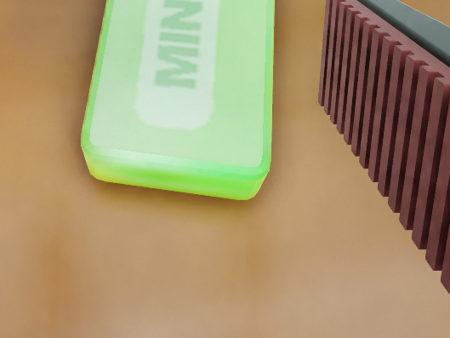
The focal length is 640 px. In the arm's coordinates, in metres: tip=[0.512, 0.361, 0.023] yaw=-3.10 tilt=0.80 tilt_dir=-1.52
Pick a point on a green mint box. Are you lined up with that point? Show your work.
Green mint box: pixel (202, 42)
Where the gripper would land if it went straight down: (145, 121)
Error right in the image ≈ 0.015 m
Error up in the image ≈ 0.021 m
Image right, in the arm's axes = (cos(yaw), sin(yaw)) = (cos(-3.10), sin(-3.10)) = (-0.999, -0.042)
Image up, in the arm's axes = (-sin(yaw), cos(yaw)) = (0.042, -0.999)
Move = error right × image right + error up × image up = 0.015 × (-0.999, -0.042) + 0.021 × (0.042, -0.999) = (-0.014, -0.022) m
Goal = tip + move = (0.512, 0.361) + (-0.014, -0.022) = (0.498, 0.339) m
Distance to move = √((-0.014)² + (-0.022)²) = 0.026 m
Lined up (within 0.02 m)? 0.026 ≥ 0.02, so no
